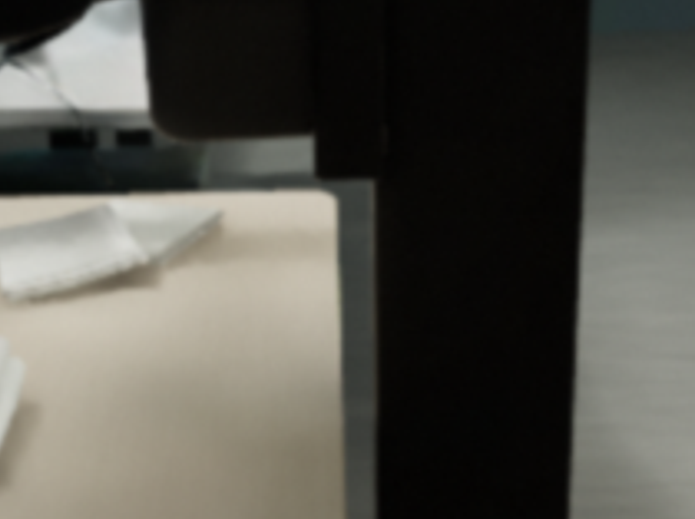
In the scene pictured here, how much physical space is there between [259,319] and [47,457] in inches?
14.18

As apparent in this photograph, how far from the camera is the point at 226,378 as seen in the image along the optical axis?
163.3cm

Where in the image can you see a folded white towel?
[57,249]

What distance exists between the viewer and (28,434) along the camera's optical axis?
1524 millimetres

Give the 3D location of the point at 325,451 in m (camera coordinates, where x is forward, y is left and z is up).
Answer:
(1.488, 0.019, -0.172)

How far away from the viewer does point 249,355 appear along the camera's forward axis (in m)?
1.69

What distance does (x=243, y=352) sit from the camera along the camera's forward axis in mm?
1692

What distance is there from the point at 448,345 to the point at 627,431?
170.8 cm

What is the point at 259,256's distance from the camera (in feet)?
6.39

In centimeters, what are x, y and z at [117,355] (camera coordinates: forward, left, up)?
(168.9, 23.5, -9.8)

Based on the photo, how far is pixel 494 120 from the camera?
1.43m

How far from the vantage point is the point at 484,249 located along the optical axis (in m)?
1.47

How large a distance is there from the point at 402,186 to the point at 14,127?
105.2 centimetres

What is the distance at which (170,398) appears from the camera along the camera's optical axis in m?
1.59
